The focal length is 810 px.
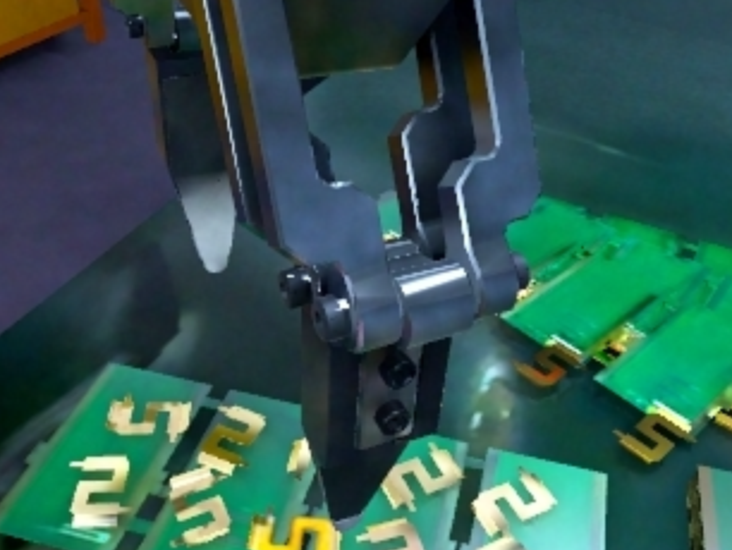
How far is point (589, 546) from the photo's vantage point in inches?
10.47

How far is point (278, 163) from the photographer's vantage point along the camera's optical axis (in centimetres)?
9.2

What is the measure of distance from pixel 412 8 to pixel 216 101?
0.092ft

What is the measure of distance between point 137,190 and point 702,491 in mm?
1676

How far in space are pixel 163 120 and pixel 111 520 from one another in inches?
5.57

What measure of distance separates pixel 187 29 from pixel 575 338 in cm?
22.2

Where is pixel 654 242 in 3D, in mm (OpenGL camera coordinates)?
(150, 17, -412)

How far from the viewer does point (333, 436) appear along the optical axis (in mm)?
123

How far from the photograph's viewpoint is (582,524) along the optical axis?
27.3 centimetres

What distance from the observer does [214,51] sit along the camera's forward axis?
102 millimetres

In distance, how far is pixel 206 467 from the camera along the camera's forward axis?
0.927ft

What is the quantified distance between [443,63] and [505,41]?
13mm

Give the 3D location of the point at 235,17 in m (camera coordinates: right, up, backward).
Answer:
(-0.014, 0.028, -0.090)

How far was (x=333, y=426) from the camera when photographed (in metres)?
0.121

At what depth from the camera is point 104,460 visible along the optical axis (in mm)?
283

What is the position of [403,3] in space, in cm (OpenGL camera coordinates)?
(0.5, 3.4, -10.1)

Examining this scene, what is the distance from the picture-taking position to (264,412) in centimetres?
30.8
